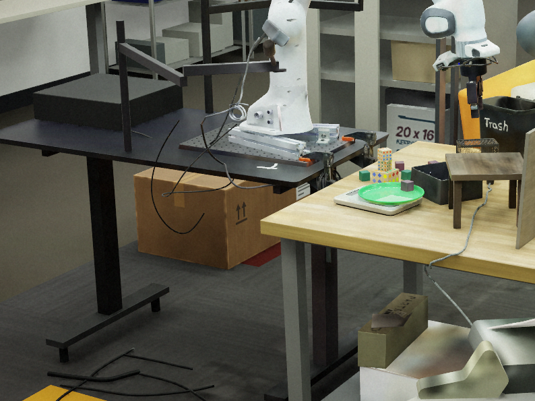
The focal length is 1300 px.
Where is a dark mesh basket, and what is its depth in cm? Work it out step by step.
Location: (496, 144)
Edges: (456, 145), (499, 145)
Apparent size = 499 − 456 = 43 px
Actual size ≈ 12.3 cm
Depth = focal length × actual size / apparent size = 1300 × 12.3 / 43 = 371.9 cm
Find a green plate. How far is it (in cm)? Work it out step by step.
Location: (383, 196)
Edges: (357, 193), (423, 193)
Apparent size = 423 − 357 = 66 px
Actual size ≈ 17.6 cm
Depth = focal length × actual size / apparent size = 1300 × 17.6 / 66 = 346.7 cm
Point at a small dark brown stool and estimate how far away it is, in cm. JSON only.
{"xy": [459, 168], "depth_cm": 327.5}
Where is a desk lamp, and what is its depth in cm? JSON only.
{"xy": [533, 28], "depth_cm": 360.5}
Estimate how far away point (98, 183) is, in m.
4.283
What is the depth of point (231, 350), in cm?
436.0
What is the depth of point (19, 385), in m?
4.135
